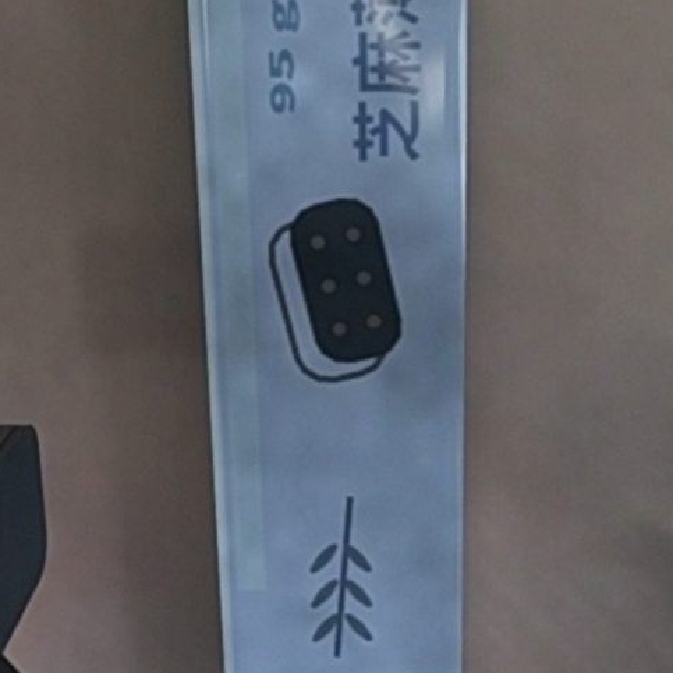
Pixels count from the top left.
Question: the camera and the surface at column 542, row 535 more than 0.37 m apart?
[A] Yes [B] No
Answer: [B] No

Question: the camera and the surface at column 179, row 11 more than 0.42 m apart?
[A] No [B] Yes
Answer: [A] No

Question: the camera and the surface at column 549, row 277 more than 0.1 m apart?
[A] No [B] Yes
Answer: [B] Yes

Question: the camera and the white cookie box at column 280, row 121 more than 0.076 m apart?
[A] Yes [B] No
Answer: [A] Yes

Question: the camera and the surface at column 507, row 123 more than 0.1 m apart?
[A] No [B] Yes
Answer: [B] Yes

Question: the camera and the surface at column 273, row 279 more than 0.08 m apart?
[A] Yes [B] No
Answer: [A] Yes

